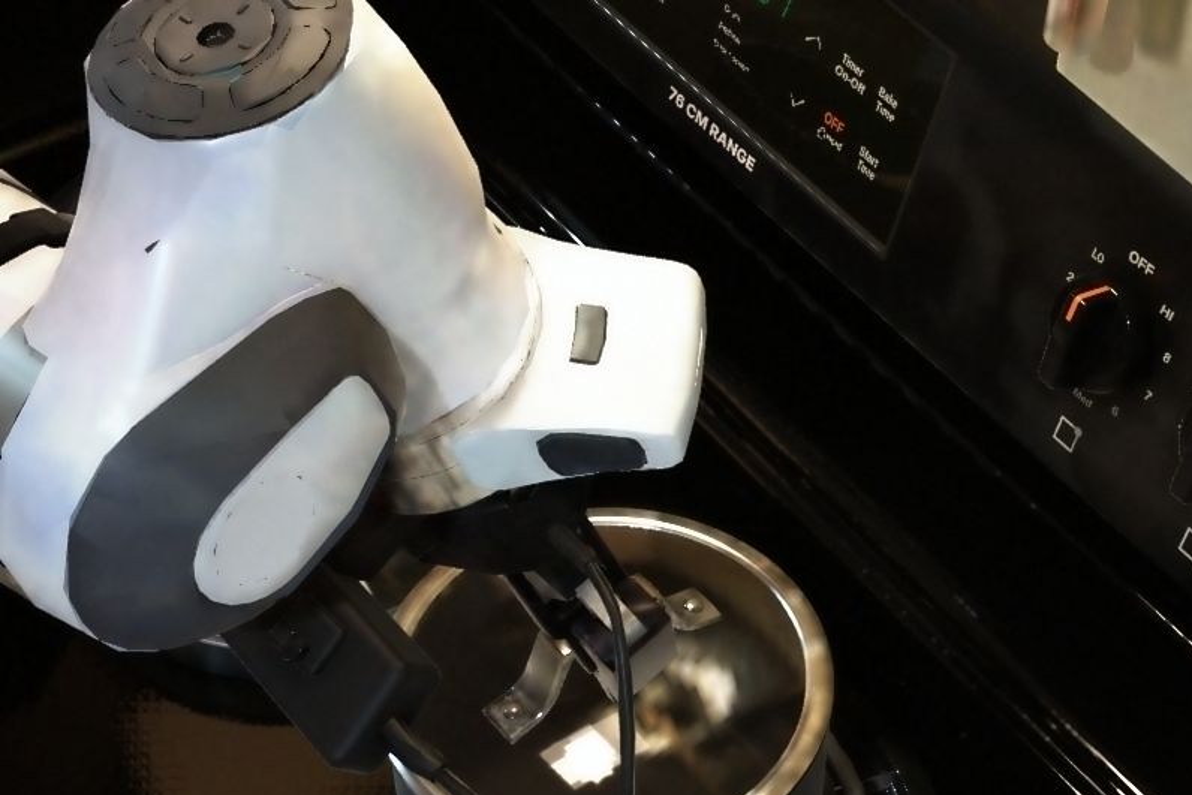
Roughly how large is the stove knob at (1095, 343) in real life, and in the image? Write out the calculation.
Real size ≈ 4.7 cm
Endpoints: (1086, 390), (1111, 272)
Apparent size = √((1111 - 1086)² + (390 - 272)²) = 121 px
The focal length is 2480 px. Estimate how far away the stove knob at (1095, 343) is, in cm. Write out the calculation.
Distance = focal length · real size / apparent size = 2480 · 4.7 / 121 = 96.3 cm
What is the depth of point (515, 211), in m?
1.321
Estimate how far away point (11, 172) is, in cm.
133.2
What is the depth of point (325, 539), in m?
0.676
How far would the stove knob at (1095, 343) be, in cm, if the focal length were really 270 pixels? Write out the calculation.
Distance = focal length · real size / apparent size = 270 · 4.7 / 121 = 10.5 cm
